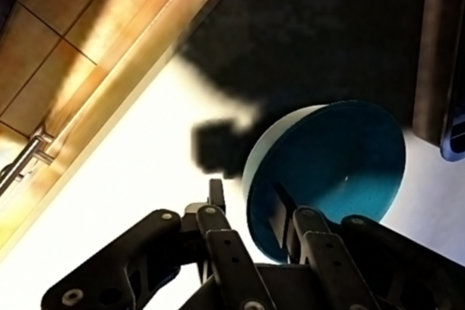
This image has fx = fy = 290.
**Is the spot at pixel [422, 125] to your left, gripper-wise? Reply YES or NO.**
NO

**How much more must the gripper move forward for its fingers to be level with the spot at pixel [422, 125]? [cm] Leave out the unit.**
6.9

**Camera frame question: should the TCP go up or down to point at the spot at pixel [422, 125]?**
up

